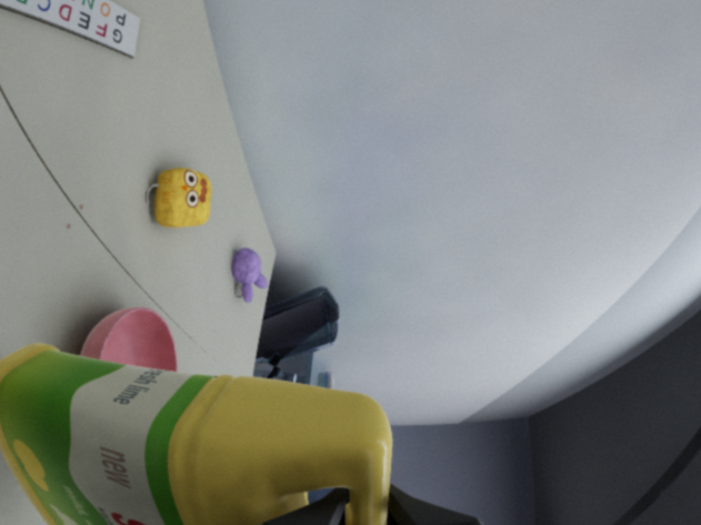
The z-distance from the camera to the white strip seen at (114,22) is 232 mm.
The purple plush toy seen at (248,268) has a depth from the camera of 630 mm.
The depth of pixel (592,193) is 685 mm.
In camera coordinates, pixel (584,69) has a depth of 445 mm.
